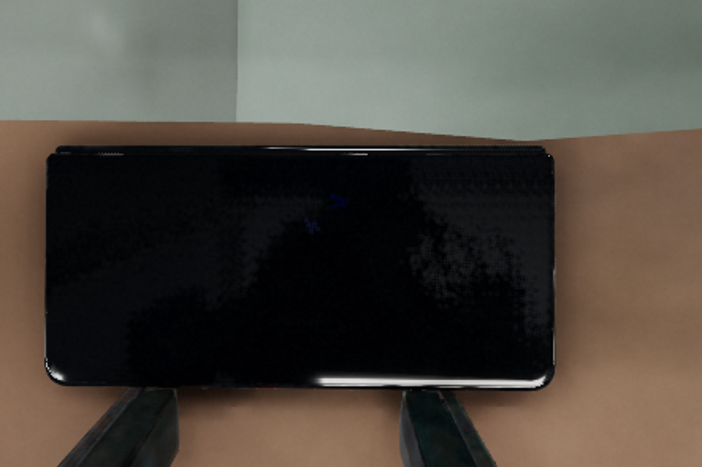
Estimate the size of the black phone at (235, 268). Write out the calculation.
Actual span ≈ 15.5 cm
Opposite edges: (44, 268), (554, 268)
Span in pixels = 554 - 44 = 510 px
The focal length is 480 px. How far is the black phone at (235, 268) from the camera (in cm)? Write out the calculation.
Distance = focal length · actual span / span in pixels = 480 · 15.5 / 510 = 14.6 cm
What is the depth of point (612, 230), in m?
0.155
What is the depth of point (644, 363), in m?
0.155
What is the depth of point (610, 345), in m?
0.155
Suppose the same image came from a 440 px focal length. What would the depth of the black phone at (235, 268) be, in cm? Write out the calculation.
Distance = focal length · actual span / span in pixels = 440 · 15.5 / 510 = 13.4 cm
